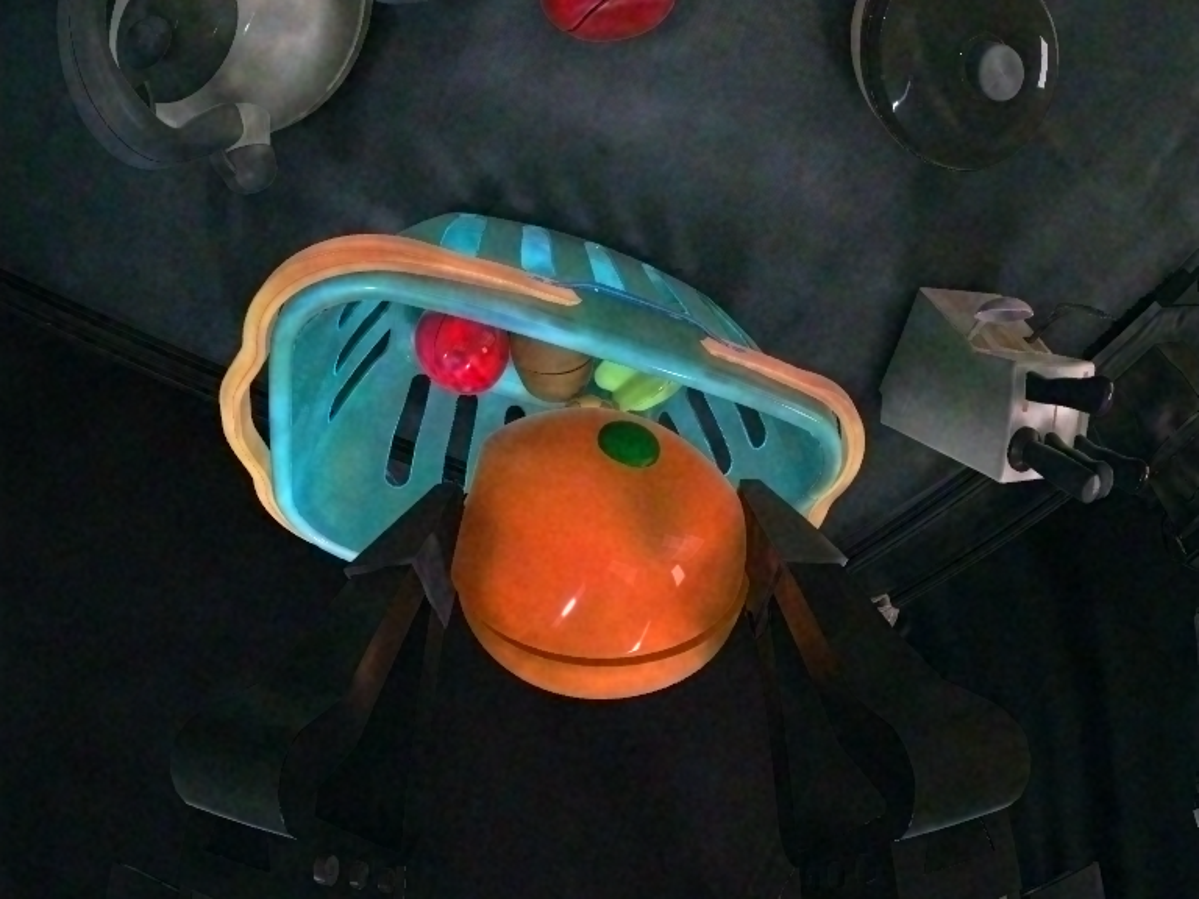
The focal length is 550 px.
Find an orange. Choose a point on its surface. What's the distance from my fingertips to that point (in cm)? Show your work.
Where the fingertips would meet: pixel (599, 503), depth: about 11.9 cm
Orange: pixel (544, 539), depth: about 8.3 cm
Ahead = object depth - fingertip depth = 8.3 - 11.9 = -3.6 cm
Right of the fingertips: about -0.8 cm
Down from the fingertips: about 0.2 cm
Distance = sqrt(ahead^2 + right^2 + down^2) = sqrt((-3.6)^2 + (-0.8)^2 + 0.2^2) = 3.7 cm
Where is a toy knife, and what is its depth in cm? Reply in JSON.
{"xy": [1098, 398], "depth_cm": 17.0}
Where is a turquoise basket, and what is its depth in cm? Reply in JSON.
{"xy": [442, 267], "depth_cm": 15.3}
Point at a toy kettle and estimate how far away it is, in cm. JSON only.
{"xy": [269, 39], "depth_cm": 13.8}
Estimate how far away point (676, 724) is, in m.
0.403
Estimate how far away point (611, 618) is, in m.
0.082
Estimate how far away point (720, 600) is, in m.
0.093
